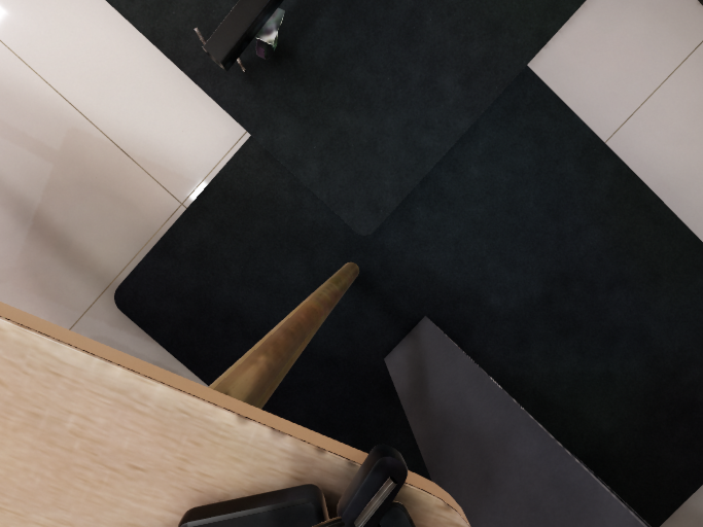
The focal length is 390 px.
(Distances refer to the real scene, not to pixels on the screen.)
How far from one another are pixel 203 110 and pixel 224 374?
68.0cm

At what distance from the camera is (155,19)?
80.4 centimetres

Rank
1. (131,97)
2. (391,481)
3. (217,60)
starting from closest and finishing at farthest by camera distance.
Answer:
(391,481)
(217,60)
(131,97)

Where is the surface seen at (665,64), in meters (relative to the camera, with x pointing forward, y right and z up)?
(0.878, 0.693, 0.441)

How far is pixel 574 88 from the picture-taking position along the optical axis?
873 mm

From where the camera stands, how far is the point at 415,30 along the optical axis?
836mm

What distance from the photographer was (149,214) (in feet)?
2.785

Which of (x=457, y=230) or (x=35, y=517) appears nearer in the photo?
(x=35, y=517)

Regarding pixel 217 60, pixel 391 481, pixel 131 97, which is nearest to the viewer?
pixel 391 481

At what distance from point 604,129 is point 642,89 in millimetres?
118

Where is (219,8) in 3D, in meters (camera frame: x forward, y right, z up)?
(0.809, -0.279, 0.536)

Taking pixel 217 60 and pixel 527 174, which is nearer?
pixel 217 60

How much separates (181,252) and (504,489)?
2.469 feet

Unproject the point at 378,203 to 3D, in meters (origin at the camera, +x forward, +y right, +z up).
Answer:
(0.868, 0.058, 0.135)

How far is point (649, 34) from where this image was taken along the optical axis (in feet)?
2.854

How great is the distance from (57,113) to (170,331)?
0.529 m

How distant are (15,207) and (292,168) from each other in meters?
0.614

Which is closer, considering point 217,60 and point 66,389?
point 66,389

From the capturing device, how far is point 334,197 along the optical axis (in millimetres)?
861

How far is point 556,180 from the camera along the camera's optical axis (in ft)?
2.910

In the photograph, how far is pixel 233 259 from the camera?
2.838 ft

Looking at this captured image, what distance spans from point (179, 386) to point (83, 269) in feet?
2.989

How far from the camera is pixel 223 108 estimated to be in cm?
83.0
